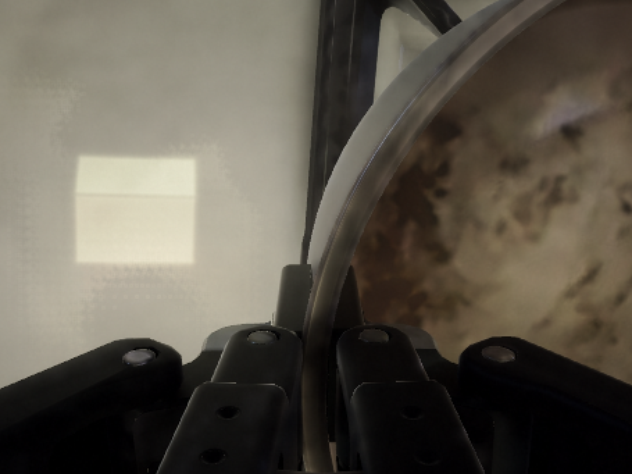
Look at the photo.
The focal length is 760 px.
closest to lens, point (261, 116) or point (593, 79) = point (593, 79)
nearest to cam (point (6, 313)|point (546, 213)) = point (546, 213)
depth of point (253, 360) (inches) = 4.3
depth reading for point (107, 303) (inches) = 10.5
camera range to point (418, 32) (inches) = 11.0
point (253, 360)–point (107, 303) distance (inches) = 6.6
